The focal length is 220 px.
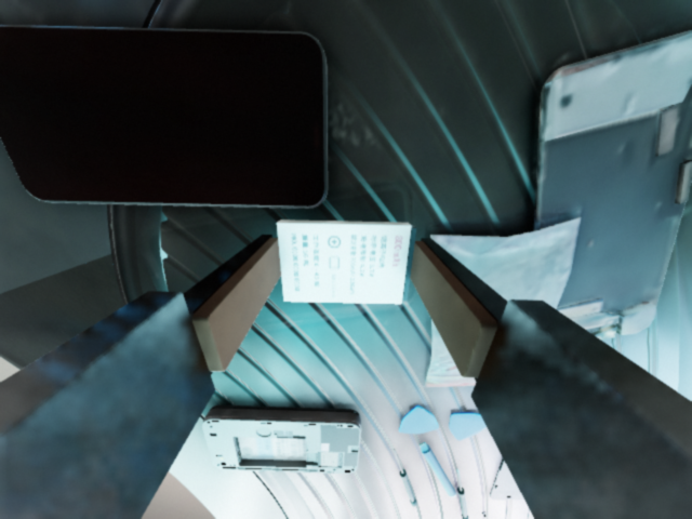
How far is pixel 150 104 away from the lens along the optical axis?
89mm

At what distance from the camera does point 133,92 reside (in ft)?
0.287

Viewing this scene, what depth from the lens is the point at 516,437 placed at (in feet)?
0.116

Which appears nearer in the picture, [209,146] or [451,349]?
[451,349]

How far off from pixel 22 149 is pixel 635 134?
26.6 cm

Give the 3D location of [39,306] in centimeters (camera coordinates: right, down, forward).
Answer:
(-18.6, 2.9, 13.3)

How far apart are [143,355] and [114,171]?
0.373 feet

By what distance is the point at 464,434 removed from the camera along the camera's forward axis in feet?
0.546

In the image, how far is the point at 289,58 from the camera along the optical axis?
0.084 metres

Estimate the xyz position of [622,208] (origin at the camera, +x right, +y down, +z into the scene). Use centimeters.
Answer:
(13.3, -2.5, 10.5)

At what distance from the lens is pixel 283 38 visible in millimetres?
81

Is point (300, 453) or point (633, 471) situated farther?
point (300, 453)

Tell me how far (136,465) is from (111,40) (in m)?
0.136

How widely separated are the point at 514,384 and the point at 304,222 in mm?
70

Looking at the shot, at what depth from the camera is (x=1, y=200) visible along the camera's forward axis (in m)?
0.111

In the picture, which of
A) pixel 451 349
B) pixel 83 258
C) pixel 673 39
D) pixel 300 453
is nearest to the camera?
pixel 451 349

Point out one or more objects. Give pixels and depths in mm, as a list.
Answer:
- black phone [145, 144]: 94 mm
- white battery [338, 260]: 83 mm
- silver open phone [239, 435]: 156 mm
- blue pick [460, 425]: 163 mm

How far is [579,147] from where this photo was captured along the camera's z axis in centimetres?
9.6
